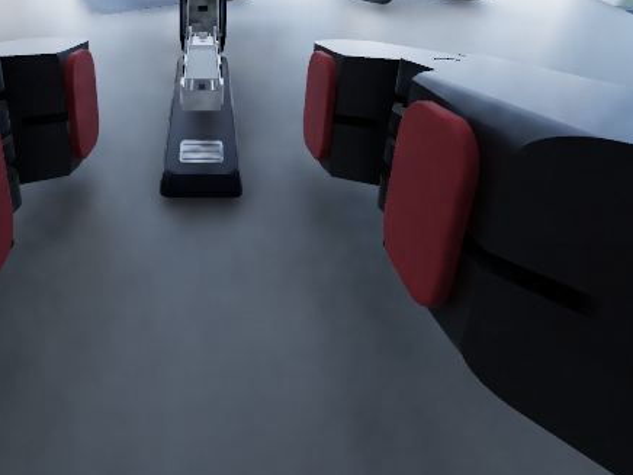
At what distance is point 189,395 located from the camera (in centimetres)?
10.7

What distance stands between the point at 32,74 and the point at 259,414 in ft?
0.34

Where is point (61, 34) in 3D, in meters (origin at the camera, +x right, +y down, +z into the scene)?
(-0.185, -0.146, 0.250)

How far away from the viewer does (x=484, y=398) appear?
127 mm

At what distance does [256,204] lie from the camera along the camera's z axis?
0.16m

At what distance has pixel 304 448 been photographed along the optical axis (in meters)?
0.11

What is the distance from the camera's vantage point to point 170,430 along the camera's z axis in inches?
3.97

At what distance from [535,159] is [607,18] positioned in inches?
17.60

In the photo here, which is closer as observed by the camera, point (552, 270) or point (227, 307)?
point (552, 270)

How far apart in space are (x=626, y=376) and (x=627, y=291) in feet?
0.04

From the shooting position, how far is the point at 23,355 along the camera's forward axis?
0.334ft

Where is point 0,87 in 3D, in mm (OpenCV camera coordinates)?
(-78, -36, 84)

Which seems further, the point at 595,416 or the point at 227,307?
the point at 227,307

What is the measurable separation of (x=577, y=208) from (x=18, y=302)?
0.417 feet

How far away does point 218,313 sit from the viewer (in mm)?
124

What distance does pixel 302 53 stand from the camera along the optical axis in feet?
0.91

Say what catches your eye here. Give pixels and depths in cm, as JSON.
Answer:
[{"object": "dark stapler", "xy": [193, 161], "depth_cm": 15.4}]
